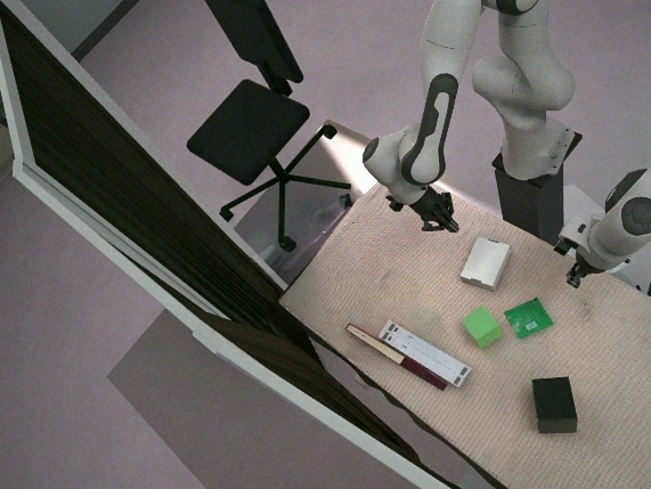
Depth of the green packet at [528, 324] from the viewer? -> The photo places the green packet at [528, 324] at a depth of 5.1 ft.
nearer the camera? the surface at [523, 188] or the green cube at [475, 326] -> From the camera's viewpoint, the closer of the surface at [523, 188] and the green cube at [475, 326] is the green cube at [475, 326].
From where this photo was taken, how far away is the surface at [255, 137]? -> The camera sees the surface at [255, 137] at a depth of 8.4 ft.
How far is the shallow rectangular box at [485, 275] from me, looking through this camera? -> Seen from the camera, the shallow rectangular box at [485, 275] lies at a depth of 5.4 ft.
